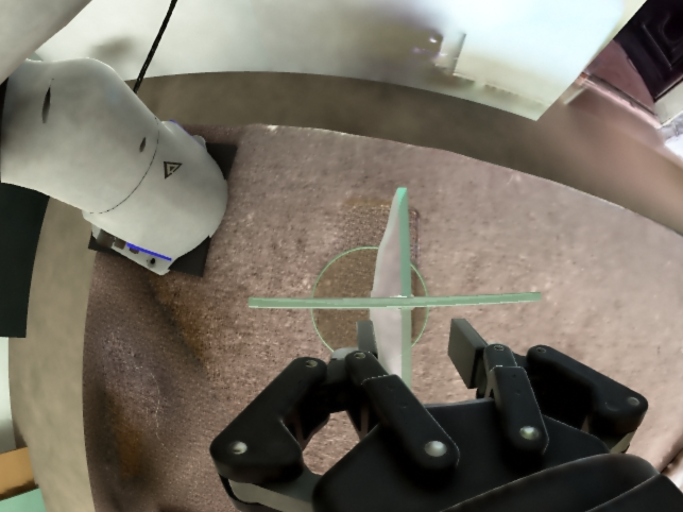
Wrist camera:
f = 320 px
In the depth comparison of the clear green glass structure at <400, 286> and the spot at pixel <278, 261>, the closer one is the clear green glass structure at <400, 286>.
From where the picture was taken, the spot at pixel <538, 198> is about 0.363 m away.
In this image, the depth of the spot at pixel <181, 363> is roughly 0.335 m.
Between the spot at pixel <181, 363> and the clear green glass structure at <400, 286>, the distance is 0.315 m.
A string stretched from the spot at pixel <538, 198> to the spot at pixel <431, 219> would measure 0.162 m.
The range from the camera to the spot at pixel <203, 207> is 0.323 m.
